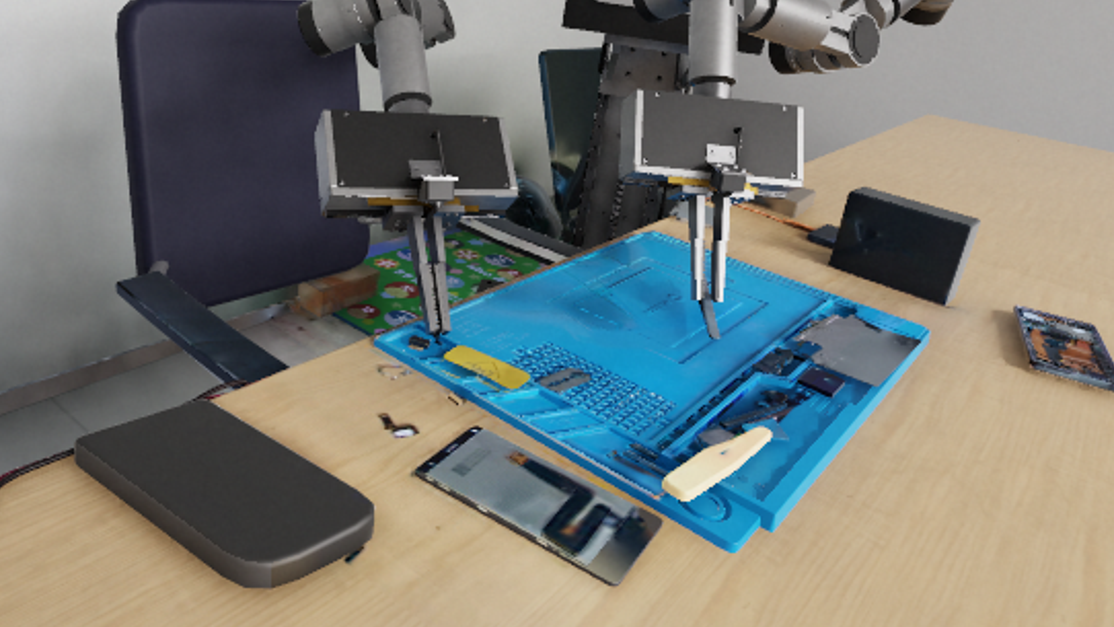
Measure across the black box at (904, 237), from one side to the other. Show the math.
Actual size ≈ 9.8 cm
Opposite edges: (888, 287), (916, 201)
Size in the image = sqrt((916 - 888)^2 + (287 - 201)^2) = 90 px
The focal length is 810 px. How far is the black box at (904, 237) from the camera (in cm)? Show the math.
Distance from the camera = focal length * actual size / size in the image = 810 * 9.8 / 90 = 88.2 cm
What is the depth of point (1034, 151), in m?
1.802
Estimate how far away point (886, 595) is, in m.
0.438
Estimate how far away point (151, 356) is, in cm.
193.7
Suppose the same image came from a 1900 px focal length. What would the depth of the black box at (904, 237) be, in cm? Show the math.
Distance from the camera = focal length * actual size / size in the image = 1900 * 9.8 / 90 = 206.9 cm
